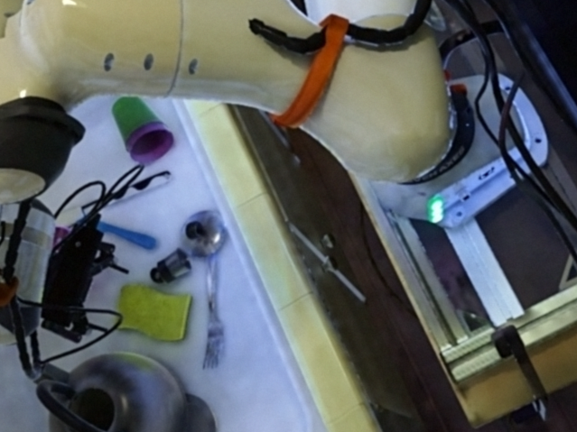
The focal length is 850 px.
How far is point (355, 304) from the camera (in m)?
1.685
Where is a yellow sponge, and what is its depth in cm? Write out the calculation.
Location: (160, 314)
Endpoints: (117, 305), (187, 319)
Apparent size = √((187 - 117)² + (319 - 305)²) = 71 px
Actual size ≈ 11.7 cm
Depth = focal length · actual size / apparent size = 850 · 11.7 / 71 = 140.1 cm
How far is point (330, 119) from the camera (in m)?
0.698
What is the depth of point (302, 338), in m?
1.092
